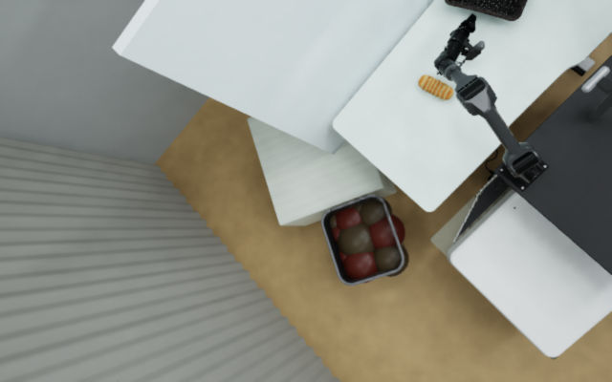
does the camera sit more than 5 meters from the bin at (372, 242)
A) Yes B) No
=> B)
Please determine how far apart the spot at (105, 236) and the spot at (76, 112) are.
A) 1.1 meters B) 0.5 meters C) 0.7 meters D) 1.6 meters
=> C)
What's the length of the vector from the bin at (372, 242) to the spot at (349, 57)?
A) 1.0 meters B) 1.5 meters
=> A)
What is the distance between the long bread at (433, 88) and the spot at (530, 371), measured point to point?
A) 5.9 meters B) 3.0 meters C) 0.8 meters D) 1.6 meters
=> D)
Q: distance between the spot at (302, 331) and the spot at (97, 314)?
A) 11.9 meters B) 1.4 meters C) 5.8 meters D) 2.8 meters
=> B)
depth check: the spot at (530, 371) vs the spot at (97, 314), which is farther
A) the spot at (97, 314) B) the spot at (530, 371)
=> B)
